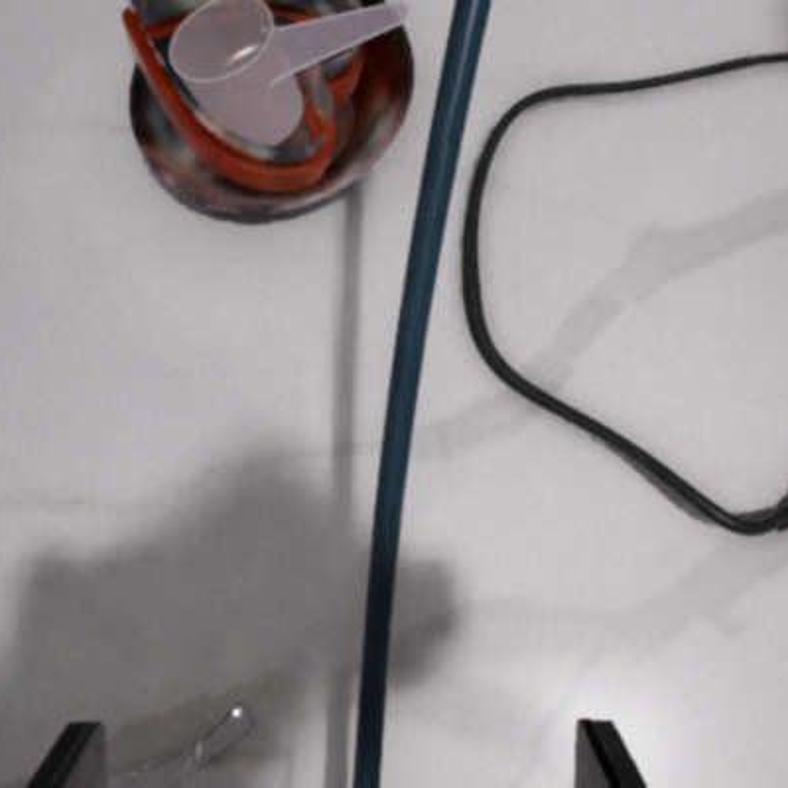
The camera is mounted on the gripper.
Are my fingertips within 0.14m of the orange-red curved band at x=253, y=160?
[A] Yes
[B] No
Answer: B
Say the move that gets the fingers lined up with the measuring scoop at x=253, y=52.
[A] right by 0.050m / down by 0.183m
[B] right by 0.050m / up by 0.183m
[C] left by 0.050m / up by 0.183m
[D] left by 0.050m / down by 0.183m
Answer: C
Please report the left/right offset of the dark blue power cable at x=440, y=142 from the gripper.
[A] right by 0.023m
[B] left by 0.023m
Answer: A
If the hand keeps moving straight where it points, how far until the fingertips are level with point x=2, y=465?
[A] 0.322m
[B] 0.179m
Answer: B
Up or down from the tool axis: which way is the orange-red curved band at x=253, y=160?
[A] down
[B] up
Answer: B
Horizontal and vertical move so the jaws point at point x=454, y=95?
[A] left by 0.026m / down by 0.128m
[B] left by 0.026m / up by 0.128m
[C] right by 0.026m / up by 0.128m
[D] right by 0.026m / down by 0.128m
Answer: C
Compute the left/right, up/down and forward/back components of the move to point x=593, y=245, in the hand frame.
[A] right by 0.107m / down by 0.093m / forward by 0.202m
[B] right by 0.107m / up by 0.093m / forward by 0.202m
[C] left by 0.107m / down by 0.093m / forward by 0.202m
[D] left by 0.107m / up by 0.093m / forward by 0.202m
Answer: B
